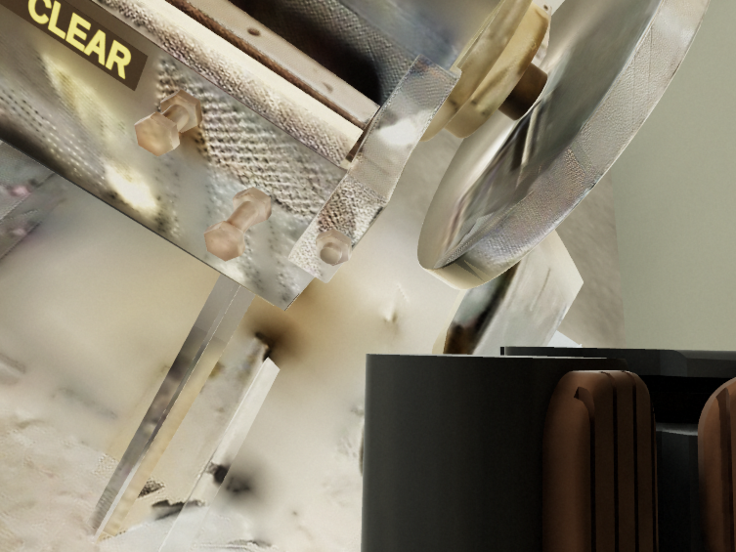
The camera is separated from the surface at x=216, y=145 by 21in.
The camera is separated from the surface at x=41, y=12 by 20in.
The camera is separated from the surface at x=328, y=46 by 23in.
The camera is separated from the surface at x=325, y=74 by 23in.
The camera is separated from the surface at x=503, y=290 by 46in.
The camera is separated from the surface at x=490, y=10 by 21in.
